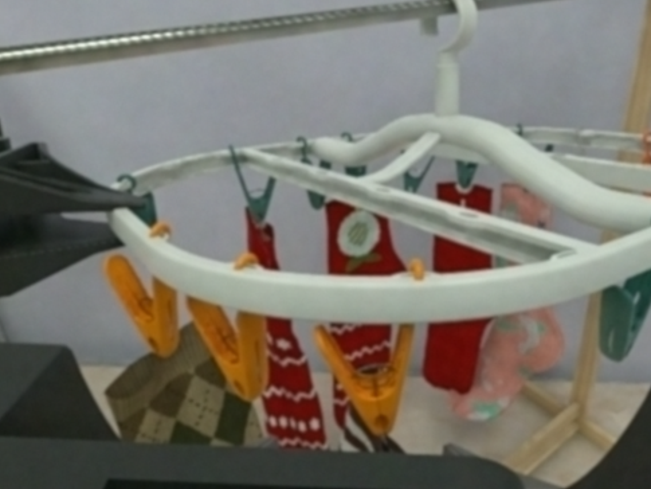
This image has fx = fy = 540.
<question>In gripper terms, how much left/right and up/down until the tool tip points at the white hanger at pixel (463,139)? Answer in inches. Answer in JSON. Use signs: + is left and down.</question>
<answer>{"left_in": -2.2, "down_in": -0.8}</answer>
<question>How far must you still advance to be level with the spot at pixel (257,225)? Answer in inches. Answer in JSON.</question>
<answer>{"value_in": 12.5}</answer>
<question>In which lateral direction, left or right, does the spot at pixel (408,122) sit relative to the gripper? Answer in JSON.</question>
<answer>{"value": "right"}</answer>
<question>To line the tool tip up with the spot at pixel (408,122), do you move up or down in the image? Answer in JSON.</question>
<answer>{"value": "up"}</answer>
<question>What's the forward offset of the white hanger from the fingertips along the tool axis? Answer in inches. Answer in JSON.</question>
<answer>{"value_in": 8.4}</answer>
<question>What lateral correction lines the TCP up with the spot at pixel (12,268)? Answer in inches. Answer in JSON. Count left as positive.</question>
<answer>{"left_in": 6.9}</answer>
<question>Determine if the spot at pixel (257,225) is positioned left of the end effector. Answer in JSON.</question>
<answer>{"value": true}</answer>
